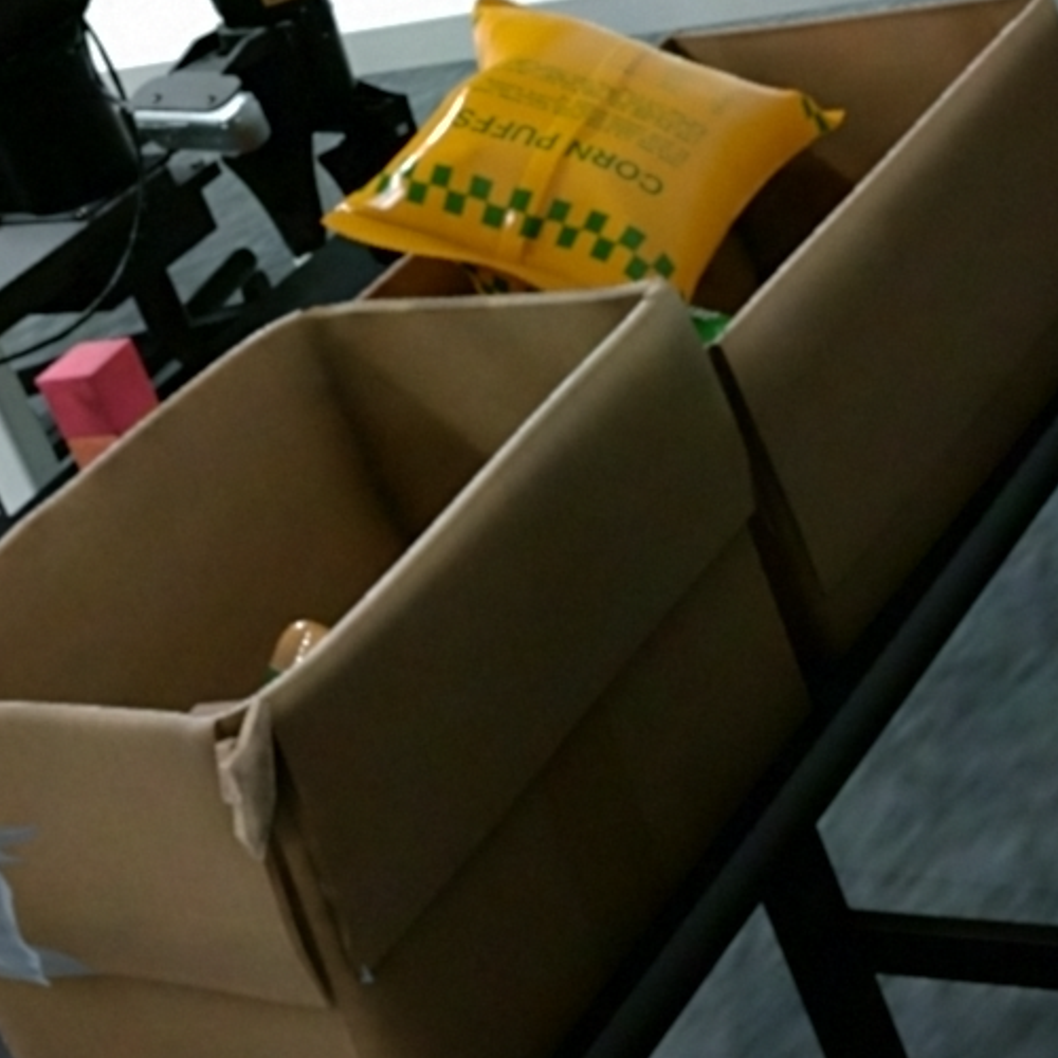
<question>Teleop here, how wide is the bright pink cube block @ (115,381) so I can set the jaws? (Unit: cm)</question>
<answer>Around 4.9 centimetres, I'd say.</answer>
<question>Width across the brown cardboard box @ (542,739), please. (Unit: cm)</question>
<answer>Close to 33.0 centimetres.</answer>
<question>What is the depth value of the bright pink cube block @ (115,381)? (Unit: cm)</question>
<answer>Close to 145.6 centimetres.</answer>
